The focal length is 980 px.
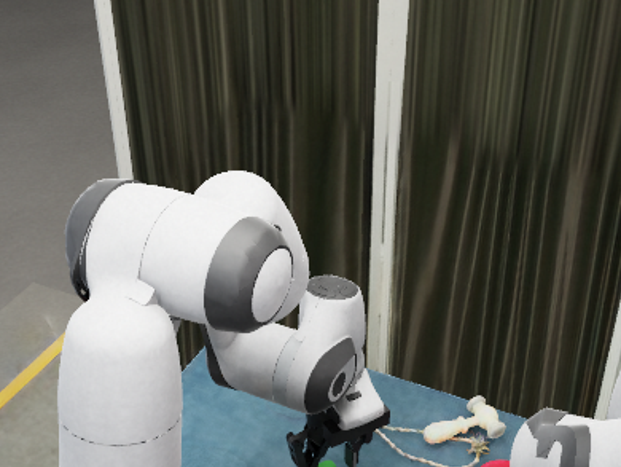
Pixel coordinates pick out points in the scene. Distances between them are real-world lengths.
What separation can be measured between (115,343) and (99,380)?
0.03m

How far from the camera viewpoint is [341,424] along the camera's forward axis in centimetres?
127.2

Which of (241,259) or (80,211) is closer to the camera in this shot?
(241,259)

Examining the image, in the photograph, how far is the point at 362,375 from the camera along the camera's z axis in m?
1.31

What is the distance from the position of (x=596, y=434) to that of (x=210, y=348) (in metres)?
0.58

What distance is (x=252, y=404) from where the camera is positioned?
1.64m

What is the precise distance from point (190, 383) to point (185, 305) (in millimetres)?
878

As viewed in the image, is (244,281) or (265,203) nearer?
(244,281)

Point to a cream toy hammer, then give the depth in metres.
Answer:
(437,429), 1.545 metres

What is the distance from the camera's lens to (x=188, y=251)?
82.3cm

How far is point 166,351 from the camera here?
32.43 inches

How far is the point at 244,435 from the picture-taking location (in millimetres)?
1579

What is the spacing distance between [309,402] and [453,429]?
44.4cm

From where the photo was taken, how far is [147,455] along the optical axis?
2.752 ft

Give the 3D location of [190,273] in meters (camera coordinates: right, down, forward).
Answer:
(-0.101, 0.034, 0.821)

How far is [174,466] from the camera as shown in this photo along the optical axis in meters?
0.88

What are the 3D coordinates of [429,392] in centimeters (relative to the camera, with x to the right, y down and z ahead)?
(20.0, 26.9, 165.8)

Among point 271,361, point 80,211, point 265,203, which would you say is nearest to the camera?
point 80,211
